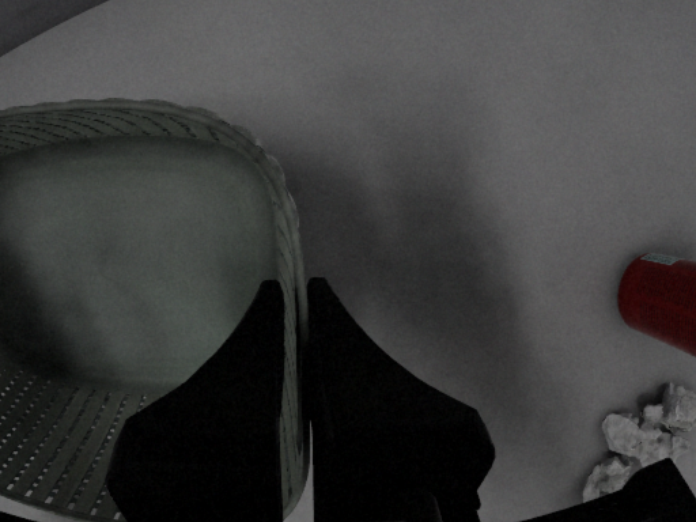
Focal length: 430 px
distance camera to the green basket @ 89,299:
18.9cm
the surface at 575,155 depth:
25.2cm
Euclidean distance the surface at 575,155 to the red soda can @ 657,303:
11.0cm
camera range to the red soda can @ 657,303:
21.8cm
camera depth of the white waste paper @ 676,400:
24.8cm
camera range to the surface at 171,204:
18.0cm
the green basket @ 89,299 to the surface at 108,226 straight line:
4.2cm
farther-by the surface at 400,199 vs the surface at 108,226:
6.6cm
